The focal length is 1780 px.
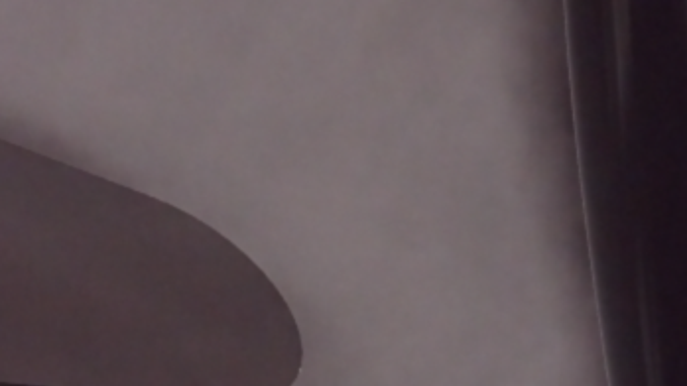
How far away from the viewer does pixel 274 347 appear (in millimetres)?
81

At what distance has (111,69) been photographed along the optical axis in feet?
0.361

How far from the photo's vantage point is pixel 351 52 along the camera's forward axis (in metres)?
0.110

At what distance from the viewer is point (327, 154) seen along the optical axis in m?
0.114

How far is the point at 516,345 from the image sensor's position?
12.5 cm

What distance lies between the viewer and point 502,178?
0.116 metres

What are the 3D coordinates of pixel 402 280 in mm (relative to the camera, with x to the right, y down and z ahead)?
(4, 6, 121)

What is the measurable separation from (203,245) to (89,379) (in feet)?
0.046

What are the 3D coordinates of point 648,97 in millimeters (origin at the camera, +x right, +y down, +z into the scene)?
(17, -5, 97)

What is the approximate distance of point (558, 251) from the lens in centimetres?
12.0

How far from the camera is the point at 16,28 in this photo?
10.8 cm
